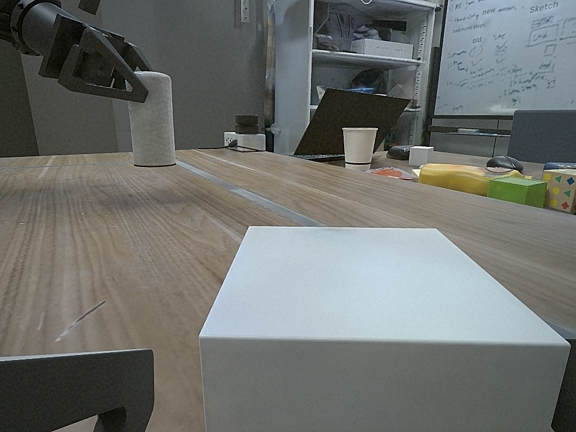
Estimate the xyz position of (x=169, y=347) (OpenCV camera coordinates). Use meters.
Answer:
(-0.055, 0.061, 0.166)

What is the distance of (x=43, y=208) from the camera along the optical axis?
40.4 cm

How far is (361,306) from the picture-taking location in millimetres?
74

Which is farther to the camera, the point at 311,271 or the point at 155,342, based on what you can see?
the point at 155,342

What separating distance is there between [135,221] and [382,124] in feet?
2.900

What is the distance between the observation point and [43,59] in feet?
1.215

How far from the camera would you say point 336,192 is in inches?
19.49

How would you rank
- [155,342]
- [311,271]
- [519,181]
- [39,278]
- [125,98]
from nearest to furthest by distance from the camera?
1. [311,271]
2. [155,342]
3. [39,278]
4. [125,98]
5. [519,181]

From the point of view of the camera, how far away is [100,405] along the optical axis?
6.2 cm

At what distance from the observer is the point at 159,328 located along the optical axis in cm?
18.1

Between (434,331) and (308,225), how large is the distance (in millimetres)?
283

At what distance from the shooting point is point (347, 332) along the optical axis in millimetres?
65

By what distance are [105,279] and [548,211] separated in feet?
1.448

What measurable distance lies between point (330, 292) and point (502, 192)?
0.522m

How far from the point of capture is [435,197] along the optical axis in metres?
0.464

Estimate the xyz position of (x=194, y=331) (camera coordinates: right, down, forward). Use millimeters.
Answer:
(-46, 57, 179)

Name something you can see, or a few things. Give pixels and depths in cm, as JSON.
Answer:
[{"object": "white paper cup", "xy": [358, 153], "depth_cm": 89.1}, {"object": "small white box", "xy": [415, 153], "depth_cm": 100.5}, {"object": "white string spool", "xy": [155, 139], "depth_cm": 40.4}]

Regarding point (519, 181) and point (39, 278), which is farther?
point (519, 181)
